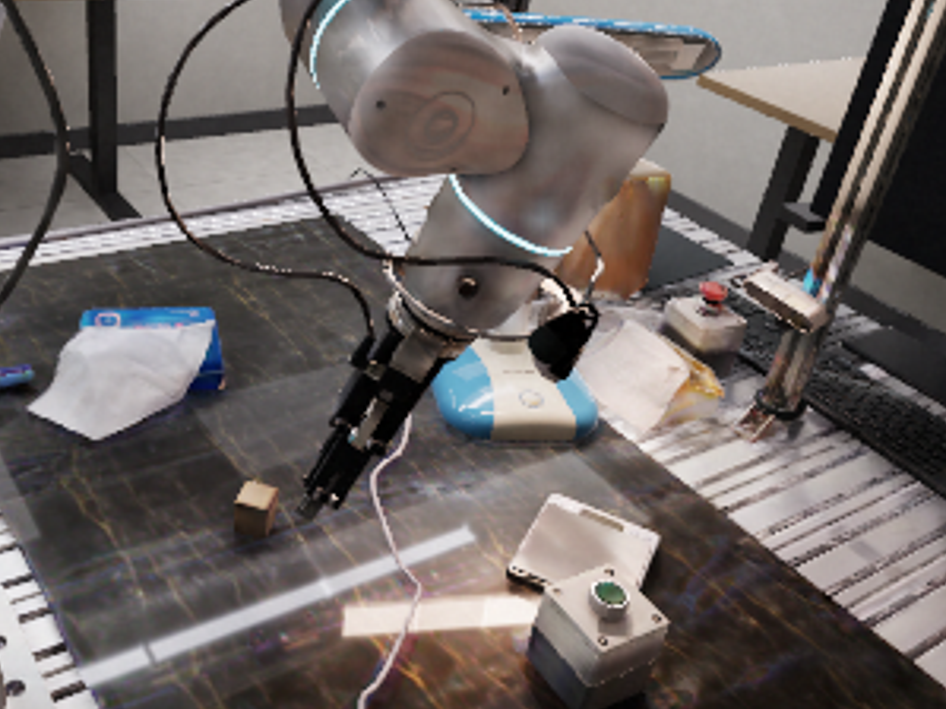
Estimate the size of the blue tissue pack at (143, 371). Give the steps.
True size: about 16.9 cm
Endpoints: (53, 376), (224, 368)
Size in the image = sqrt((224 - 53)^2 + (376 - 368)^2) = 171 px
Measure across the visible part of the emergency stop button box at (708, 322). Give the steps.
True size: about 8.6 cm
Endpoints: (678, 300), (739, 345)
Size in the image = sqrt((739 - 678)^2 + (345 - 300)^2) = 76 px
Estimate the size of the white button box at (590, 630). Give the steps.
True size: about 10.4 cm
Endpoints: (553, 585), (639, 689)
Size in the image = sqrt((639 - 553)^2 + (689 - 585)^2) = 135 px
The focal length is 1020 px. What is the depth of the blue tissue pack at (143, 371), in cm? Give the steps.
Distance = focal length * true size / size in the image = 1020 * 16.9 / 171 = 100.8 cm
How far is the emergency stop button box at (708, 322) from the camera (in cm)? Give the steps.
Distance = focal length * true size / size in the image = 1020 * 8.6 / 76 = 115.4 cm
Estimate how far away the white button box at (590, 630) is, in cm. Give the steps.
Distance = focal length * true size / size in the image = 1020 * 10.4 / 135 = 78.6 cm
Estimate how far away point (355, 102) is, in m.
0.59
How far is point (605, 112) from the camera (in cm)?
61.3
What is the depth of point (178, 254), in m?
1.30
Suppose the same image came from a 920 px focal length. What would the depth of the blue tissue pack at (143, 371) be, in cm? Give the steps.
Distance = focal length * true size / size in the image = 920 * 16.9 / 171 = 90.9 cm
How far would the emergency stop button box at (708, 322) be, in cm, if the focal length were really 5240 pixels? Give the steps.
Distance = focal length * true size / size in the image = 5240 * 8.6 / 76 = 592.9 cm
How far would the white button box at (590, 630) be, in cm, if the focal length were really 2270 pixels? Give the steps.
Distance = focal length * true size / size in the image = 2270 * 10.4 / 135 = 174.9 cm
